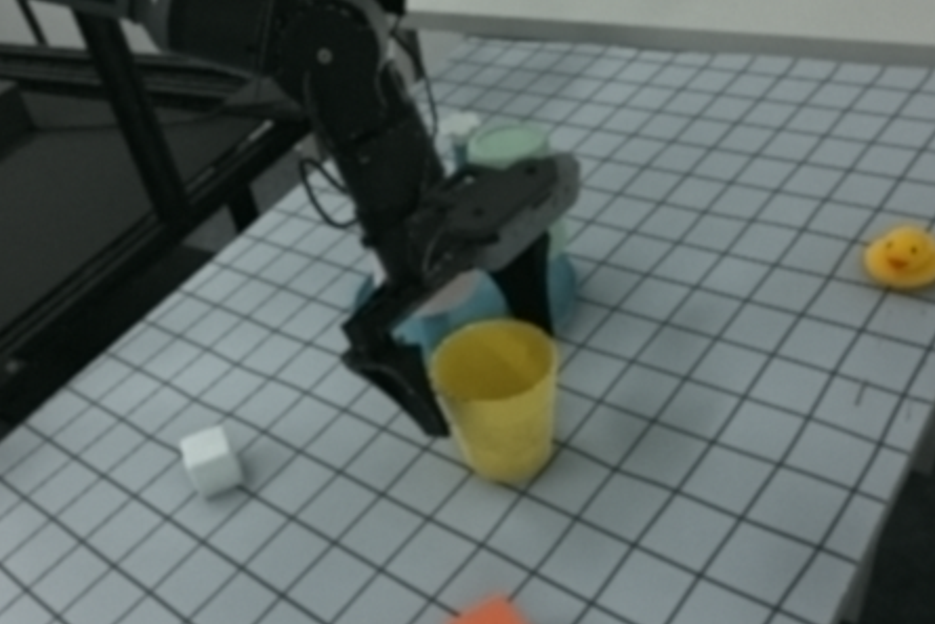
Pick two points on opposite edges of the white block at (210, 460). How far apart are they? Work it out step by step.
Actual size ≈ 4.2 cm
Edges: (200, 433), (222, 489)
Size in pixels = sqrt((222 - 200)^2 + (489 - 433)^2) = 60 px
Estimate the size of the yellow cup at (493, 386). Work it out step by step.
Actual size ≈ 10.2 cm
Edges: (493, 321), (493, 480)
Size in pixels = 480 - 321 = 159 px
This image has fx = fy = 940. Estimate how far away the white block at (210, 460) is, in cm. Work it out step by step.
Distance from the camera = focal length * actual size / size in pixels = 940 * 4.2 / 60 = 65.8 cm
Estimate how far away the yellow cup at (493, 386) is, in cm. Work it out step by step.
Distance from the camera = focal length * actual size / size in pixels = 940 * 10.2 / 159 = 60.3 cm
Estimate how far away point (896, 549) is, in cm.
133.4
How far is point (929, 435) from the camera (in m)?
1.371
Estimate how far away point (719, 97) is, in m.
0.907
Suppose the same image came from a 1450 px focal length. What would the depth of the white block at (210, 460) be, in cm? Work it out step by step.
Distance from the camera = focal length * actual size / size in pixels = 1450 * 4.2 / 60 = 101.5 cm
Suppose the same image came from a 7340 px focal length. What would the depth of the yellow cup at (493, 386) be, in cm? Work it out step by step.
Distance from the camera = focal length * actual size / size in pixels = 7340 * 10.2 / 159 = 470.9 cm
